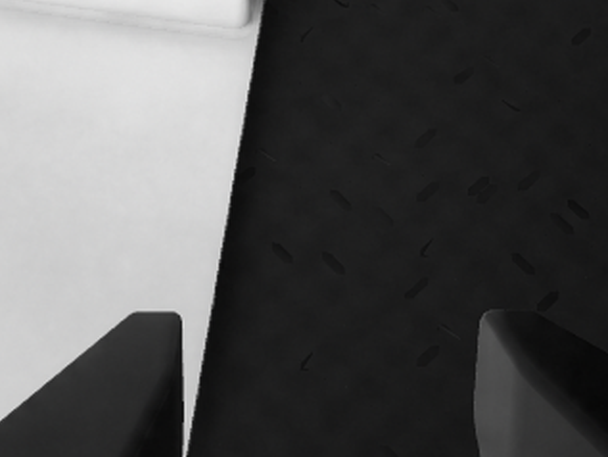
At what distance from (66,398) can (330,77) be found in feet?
0.663

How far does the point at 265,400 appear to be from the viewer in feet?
0.841

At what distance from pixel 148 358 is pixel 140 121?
6.99 inches

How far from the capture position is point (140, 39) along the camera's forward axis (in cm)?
27.8

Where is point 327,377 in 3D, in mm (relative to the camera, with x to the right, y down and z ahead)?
(4, 28, 259)

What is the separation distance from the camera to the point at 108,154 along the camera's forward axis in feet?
0.876

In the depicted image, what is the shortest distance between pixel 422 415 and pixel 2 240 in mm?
87

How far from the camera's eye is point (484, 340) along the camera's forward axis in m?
0.109

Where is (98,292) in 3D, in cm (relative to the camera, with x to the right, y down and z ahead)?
(-3.9, 1.2, 25.5)

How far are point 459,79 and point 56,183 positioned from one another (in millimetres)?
87

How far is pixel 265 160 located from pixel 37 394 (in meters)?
0.189

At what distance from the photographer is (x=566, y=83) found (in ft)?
0.941

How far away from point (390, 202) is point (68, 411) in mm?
191

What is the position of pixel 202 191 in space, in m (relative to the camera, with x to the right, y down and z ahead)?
(-0.020, -0.007, 0.265)

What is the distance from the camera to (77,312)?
0.832ft

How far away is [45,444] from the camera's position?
3.19 inches

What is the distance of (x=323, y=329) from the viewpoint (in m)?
0.263

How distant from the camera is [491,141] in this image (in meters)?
0.281
